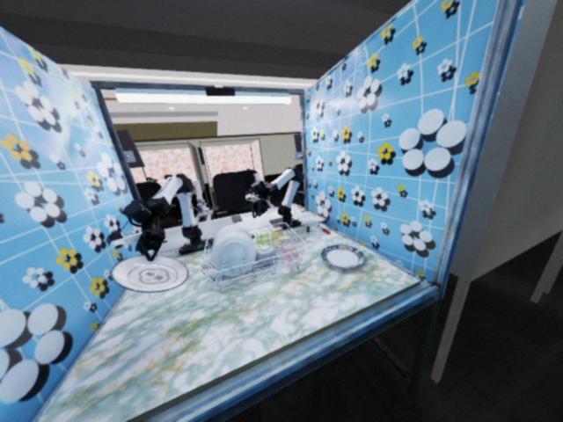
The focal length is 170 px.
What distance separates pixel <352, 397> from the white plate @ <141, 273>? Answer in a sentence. I get 1.200 metres.
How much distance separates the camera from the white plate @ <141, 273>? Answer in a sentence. Its depth is about 0.517 metres.
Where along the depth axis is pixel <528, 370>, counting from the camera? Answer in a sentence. The depth is 0.921 metres.
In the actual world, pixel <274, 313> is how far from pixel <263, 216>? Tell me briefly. 0.990 metres or so.
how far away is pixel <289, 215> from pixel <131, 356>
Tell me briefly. Approximately 0.924 metres.
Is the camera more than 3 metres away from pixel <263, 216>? No.
